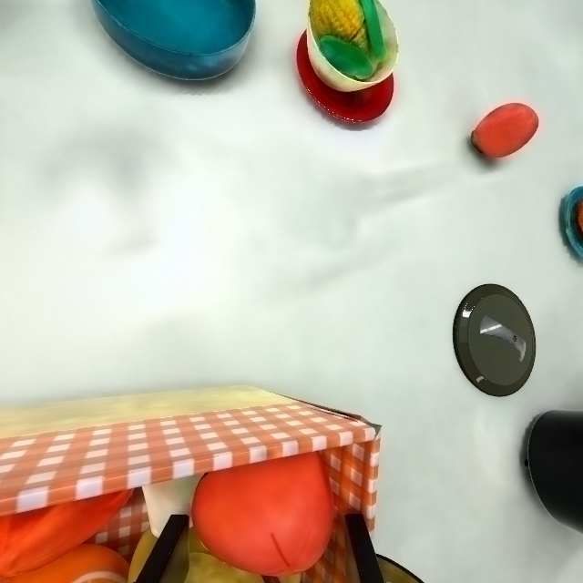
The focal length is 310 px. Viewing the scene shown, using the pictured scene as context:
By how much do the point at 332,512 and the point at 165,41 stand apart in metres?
0.318

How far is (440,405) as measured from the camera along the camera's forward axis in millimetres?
282

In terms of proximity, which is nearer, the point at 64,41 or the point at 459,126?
the point at 64,41

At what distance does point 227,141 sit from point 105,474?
0.233 m

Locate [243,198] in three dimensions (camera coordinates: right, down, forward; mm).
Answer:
(-37, -73, 242)

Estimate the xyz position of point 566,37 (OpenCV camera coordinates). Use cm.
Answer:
(38.4, -35.5, 43.5)

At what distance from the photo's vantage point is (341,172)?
10.89 inches

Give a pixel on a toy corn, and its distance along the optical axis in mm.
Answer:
(332, 23), 230 mm

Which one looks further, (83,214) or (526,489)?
(526,489)

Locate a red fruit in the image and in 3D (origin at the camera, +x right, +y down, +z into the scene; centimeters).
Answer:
(521, 123), at (21.5, -15.7, 29.1)

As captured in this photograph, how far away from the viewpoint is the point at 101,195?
0.683 ft

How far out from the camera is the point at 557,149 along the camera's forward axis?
0.394 meters

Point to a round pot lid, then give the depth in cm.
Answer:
(483, 348), 29.4 cm

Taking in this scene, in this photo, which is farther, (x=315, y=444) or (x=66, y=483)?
(x=315, y=444)

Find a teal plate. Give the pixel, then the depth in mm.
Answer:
(575, 200), 382 mm

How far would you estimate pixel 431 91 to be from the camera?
0.329 m

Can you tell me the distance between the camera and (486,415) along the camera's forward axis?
0.981 feet

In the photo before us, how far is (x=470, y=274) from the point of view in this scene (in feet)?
1.034

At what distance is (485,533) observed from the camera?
0.281 metres

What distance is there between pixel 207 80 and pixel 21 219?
166mm

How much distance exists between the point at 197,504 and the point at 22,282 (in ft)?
0.552
